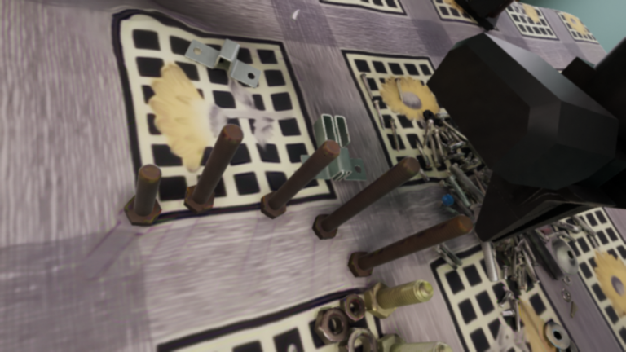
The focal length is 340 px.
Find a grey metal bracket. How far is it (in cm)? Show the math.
Location: (208, 56)
Opposite edges: (191, 41), (260, 72)
Span in the image = sqrt((260 - 191)^2 + (72 - 41)^2) = 76 px
Physical span ≈ 4.8 cm
Depth = focal length * physical span / span in the image = 340 * 4.8 / 76 = 21.5 cm
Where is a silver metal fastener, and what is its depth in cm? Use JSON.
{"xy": [486, 248], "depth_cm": 21.3}
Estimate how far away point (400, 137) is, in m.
0.28
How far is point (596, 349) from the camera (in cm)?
27.0
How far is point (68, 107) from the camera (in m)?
0.17
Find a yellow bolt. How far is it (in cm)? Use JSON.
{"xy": [380, 305], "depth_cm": 19.6}
